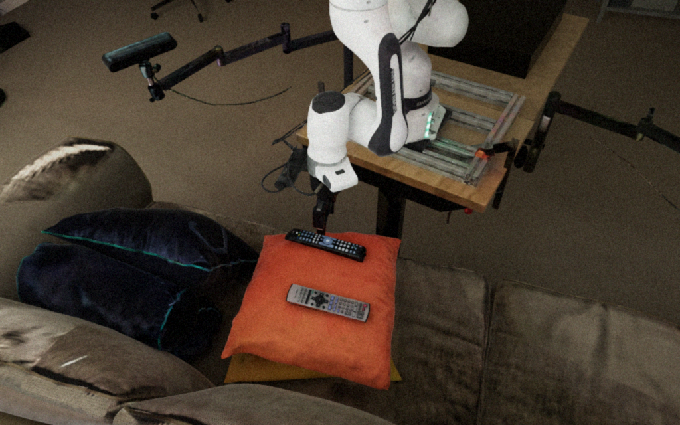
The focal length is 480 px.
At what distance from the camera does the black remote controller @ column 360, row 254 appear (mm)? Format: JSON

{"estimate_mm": 1230}

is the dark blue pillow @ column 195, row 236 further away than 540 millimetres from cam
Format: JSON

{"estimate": true}

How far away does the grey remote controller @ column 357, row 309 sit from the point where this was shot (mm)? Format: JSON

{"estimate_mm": 1119}

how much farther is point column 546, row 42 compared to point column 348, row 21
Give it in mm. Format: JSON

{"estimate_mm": 871}

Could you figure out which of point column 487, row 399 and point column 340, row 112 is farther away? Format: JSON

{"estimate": "point column 487, row 399"}

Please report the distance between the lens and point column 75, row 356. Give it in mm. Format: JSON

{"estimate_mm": 857}

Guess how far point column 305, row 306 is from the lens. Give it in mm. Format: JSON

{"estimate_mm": 1116}

